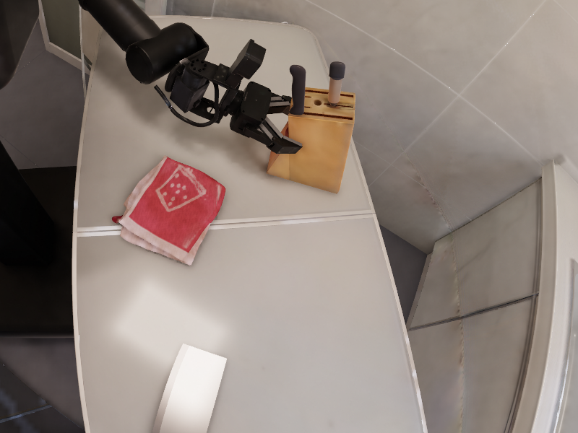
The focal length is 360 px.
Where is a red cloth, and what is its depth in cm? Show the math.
Position in the image: (175, 214)
Edge pixels: (133, 190), (208, 228)
Span in pixels = √((208 - 133)² + (228 - 190)²) = 84 px
Physical span ≈ 15.4 cm
Depth = focal length × physical span / span in pixels = 360 × 15.4 / 84 = 66.0 cm
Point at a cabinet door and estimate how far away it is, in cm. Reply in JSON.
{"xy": [475, 277], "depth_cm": 106.7}
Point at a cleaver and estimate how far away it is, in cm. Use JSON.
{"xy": [185, 383], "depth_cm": 50.2}
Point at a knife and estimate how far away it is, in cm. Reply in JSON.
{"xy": [299, 109], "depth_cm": 54.2}
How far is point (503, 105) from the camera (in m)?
0.876
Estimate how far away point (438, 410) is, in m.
0.834
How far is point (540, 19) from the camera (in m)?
0.634
